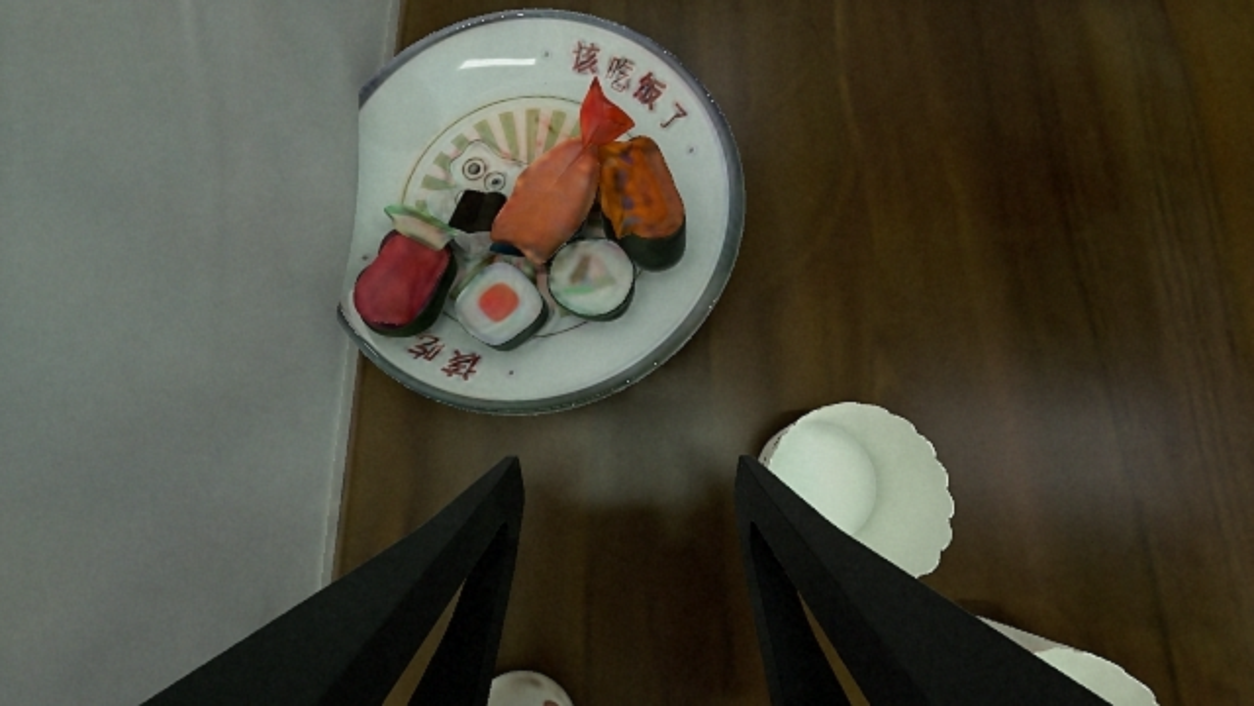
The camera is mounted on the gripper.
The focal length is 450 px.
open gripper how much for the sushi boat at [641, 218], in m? About 0.032m, judging by the image.
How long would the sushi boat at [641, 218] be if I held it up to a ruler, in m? 0.053m.
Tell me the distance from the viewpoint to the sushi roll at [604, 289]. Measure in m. That's 0.187m.
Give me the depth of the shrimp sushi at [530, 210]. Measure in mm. The shrimp sushi at [530, 210] sits about 186mm away.
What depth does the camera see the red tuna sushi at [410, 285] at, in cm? Around 18.4cm.
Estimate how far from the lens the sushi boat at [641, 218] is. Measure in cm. The camera is 17.4cm from the sushi boat at [641, 218].
